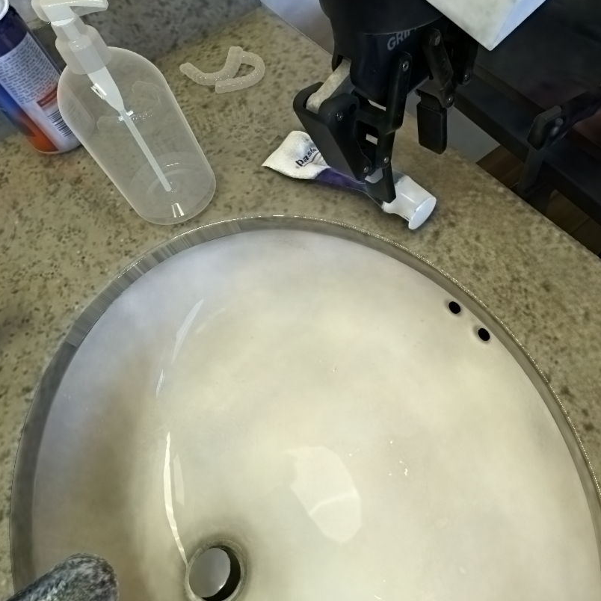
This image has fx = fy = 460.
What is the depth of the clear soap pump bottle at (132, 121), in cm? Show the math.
True size ≈ 12.9 cm
Edge pixels: (93, 72), (202, 209)
Size in pixels = √((202 − 93)² + (209 − 72)²) = 175 px
Distance from the camera = focal length × true size ÷ size in pixels = 460 × 12.9 ÷ 175 = 33.9 cm
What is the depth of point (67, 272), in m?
0.39
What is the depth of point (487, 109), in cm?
45.0
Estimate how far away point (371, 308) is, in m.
0.44
